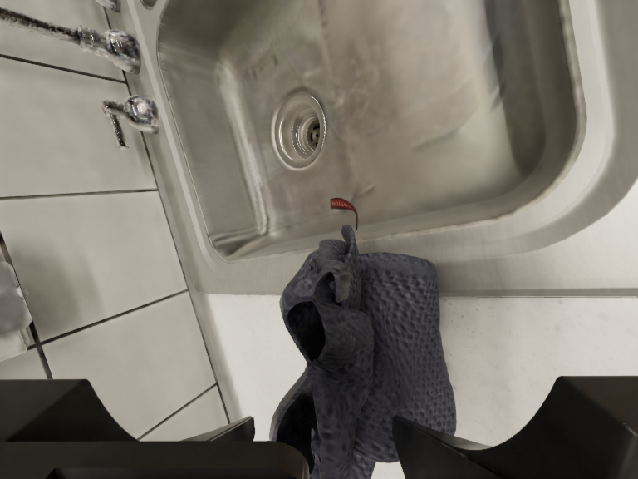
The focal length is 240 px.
In this image, the depth of pixel column 376, row 49 is roughly 0.288 m.
Comparing how far pixel column 627, row 195 and pixel column 184, row 347 are from the camera, the farther is pixel column 184, row 347.
Judging by eye, pixel column 568, row 259 is 0.130 m from the camera.
